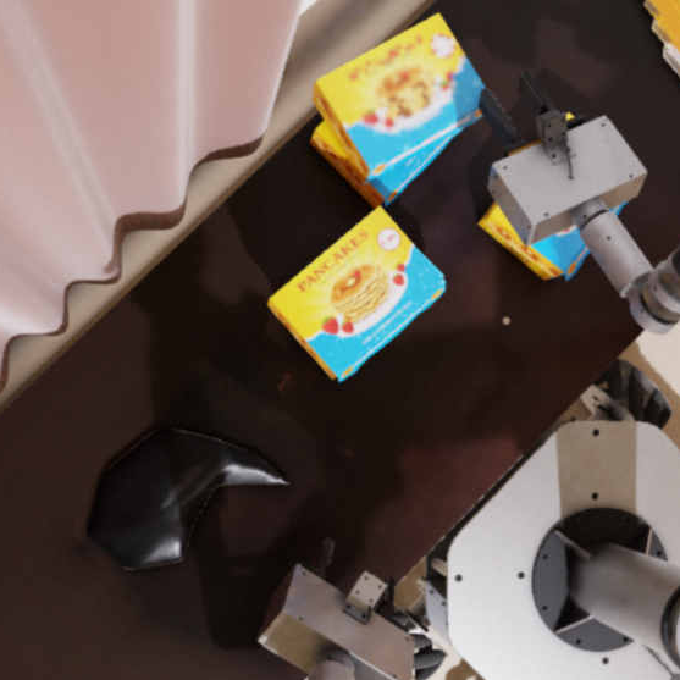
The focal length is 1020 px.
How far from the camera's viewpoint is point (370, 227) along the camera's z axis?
1157 mm

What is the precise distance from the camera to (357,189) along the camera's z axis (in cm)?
129.5

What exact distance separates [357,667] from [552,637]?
873mm

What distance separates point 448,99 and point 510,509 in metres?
0.774

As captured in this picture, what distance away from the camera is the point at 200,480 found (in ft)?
4.014

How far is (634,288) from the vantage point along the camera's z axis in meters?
1.015

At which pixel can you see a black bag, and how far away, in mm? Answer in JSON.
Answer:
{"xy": [171, 496], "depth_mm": 1216}

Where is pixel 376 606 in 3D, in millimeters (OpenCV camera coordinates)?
(38, 278, 1043)

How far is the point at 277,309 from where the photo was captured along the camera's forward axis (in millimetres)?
1140

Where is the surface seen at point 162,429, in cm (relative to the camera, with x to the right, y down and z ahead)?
(-21.2, 10.8, 123.3)

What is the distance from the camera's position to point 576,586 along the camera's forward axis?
5.369 ft

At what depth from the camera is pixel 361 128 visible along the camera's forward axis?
115.6 centimetres

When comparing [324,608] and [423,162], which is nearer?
[324,608]

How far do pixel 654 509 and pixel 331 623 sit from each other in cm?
97.2

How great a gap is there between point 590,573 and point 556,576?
93 mm

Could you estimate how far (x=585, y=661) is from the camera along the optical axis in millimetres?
1688

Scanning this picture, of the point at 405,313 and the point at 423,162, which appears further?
the point at 423,162

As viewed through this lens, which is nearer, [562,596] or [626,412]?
[562,596]
